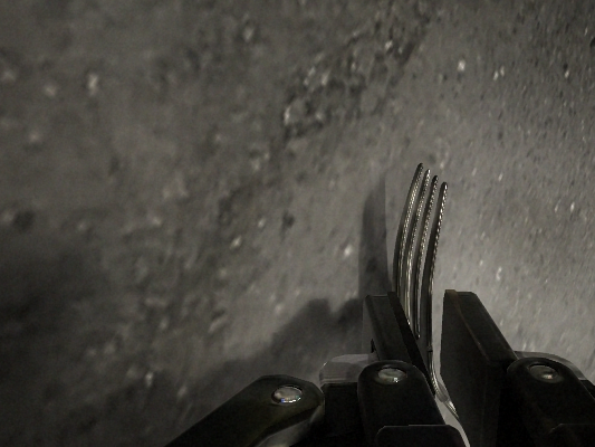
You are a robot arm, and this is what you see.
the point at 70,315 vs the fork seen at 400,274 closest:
the point at 70,315
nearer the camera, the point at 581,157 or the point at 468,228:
the point at 468,228
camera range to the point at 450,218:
0.22 m
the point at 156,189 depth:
0.15 m
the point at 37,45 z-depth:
0.13 m
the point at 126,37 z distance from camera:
0.14 m
